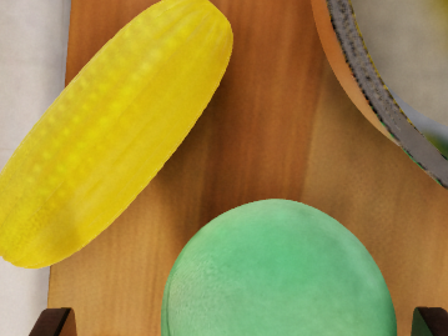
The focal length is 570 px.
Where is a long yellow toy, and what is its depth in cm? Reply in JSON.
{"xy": [85, 182], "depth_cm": 14.7}
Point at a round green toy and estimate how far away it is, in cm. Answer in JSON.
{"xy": [318, 330], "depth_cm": 12.4}
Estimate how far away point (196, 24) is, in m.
0.144
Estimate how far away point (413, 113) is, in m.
0.172
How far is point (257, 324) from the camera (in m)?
0.125
